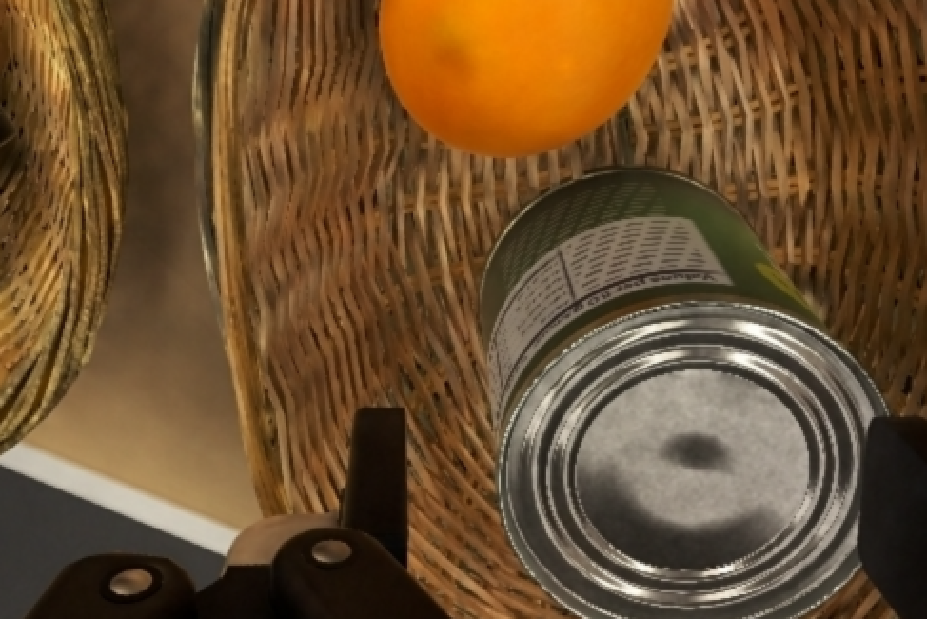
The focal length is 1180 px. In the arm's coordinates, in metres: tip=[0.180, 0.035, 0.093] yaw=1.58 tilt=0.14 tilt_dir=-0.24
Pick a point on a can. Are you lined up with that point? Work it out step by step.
Can: pixel (631, 389)
Going straight down, the gripper lands at: (593, 343)
Gap right in the picture: about 0.007 m
Gap up in the picture: about -0.008 m
Picture right, in the arm's axes = (cos(yaw), sin(yaw)) = (cos(1.58), sin(1.58)) = (-0.009, 1.000)
Picture up, in the arm's axes = (-sin(yaw), cos(yaw)) = (-1.000, -0.009)
Move = gap right * picture right + gap up * picture up = 0.007 * (-0.009, 1.000) + (-0.008) * (-1.000, -0.009) = (0.008, 0.007) m
Goal = tip + move = (0.180, 0.035) + (0.008, 0.007) = (0.188, 0.042) m
Length of the move = sqrt(0.008^2 + 0.007^2) = 0.011 m
Lined up (within 0.02 m)? 0.011 < 0.02, so yes
